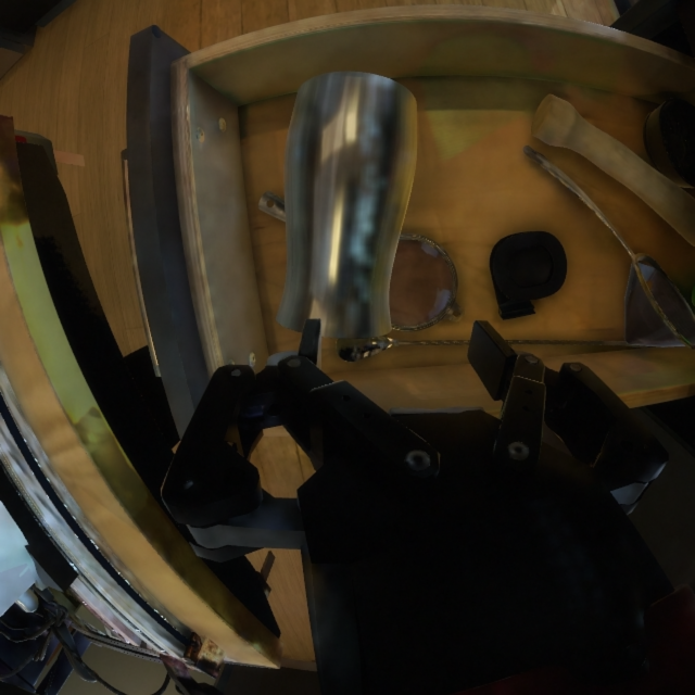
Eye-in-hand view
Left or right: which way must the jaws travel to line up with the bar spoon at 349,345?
Left
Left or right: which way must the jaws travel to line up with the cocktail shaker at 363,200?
Left
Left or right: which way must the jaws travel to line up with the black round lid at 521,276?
Right
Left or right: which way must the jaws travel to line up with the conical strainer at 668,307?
Right
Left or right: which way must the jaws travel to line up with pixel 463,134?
Right
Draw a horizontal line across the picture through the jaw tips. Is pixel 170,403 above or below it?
Below
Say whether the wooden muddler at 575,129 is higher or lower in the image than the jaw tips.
Higher
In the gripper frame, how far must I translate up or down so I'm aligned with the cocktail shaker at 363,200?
5.6 cm up
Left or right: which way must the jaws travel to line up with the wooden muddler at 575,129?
Right
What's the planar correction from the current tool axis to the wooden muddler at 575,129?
14.6 cm right, 12.3 cm up
